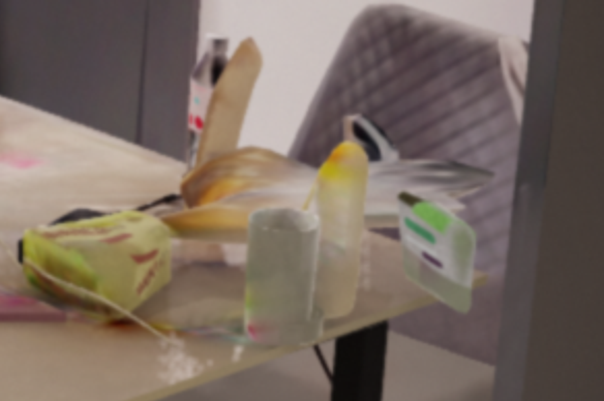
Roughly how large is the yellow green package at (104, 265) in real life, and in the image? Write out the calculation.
True span ~ 18.6 cm
Edge pixels: (23, 265), (169, 265)
Apparent span = 169 - 23 = 146 px
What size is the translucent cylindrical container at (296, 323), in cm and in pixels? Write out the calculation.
True span ~ 16.9 cm
Edge pixels: (284, 209), (284, 345)
Apparent span = 345 - 209 = 136 px
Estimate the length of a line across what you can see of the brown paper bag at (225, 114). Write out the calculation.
True span ~ 16.5 cm
Edge pixels: (213, 157), (249, 37)
Apparent span = sqrt((249 - 213)**2 + (157 - 37)**2) = 125 px
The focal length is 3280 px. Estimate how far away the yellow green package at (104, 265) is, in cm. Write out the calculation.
Depth = focal length * true span / apparent span = 3280 * 18.6 / 146 = 417.9 cm
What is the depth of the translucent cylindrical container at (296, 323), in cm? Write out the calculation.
Depth = focal length * true span / apparent span = 3280 * 16.9 / 136 = 407.6 cm
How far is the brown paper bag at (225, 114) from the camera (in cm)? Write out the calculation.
Depth = focal length * true span / apparent span = 3280 * 16.5 / 125 = 433.0 cm
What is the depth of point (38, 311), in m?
4.06
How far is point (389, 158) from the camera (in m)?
4.29
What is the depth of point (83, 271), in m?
4.09
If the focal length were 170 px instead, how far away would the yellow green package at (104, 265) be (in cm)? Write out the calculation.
Depth = focal length * true span / apparent span = 170 * 18.6 / 146 = 21.7 cm
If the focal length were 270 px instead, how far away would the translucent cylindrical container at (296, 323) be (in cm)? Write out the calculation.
Depth = focal length * true span / apparent span = 270 * 16.9 / 136 = 33.6 cm
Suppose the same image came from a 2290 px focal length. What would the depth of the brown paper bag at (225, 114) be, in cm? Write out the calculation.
Depth = focal length * true span / apparent span = 2290 * 16.5 / 125 = 302.3 cm
